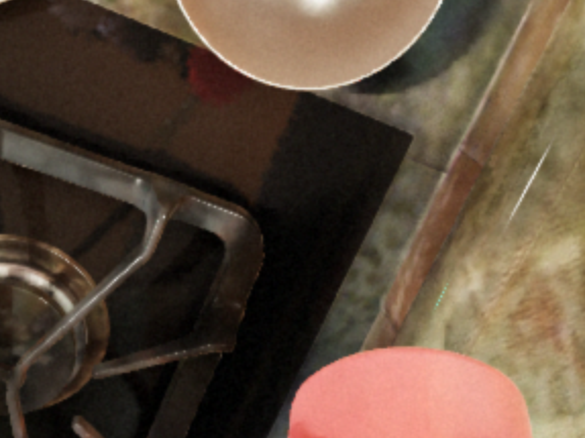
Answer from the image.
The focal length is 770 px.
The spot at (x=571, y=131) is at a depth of 0.248 metres.
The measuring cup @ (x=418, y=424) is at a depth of 0.143 metres.
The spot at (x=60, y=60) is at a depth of 0.374 metres.
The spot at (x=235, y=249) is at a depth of 0.395 metres.
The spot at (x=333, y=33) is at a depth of 0.373 metres.
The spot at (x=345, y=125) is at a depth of 0.410 metres.
